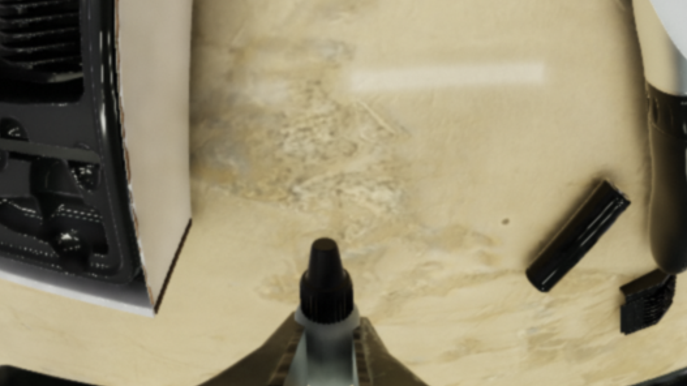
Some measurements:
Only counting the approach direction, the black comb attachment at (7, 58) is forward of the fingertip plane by 3.0 cm.
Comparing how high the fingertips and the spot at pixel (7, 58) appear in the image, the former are lower.
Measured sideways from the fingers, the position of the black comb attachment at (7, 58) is 10.8 cm to the left.
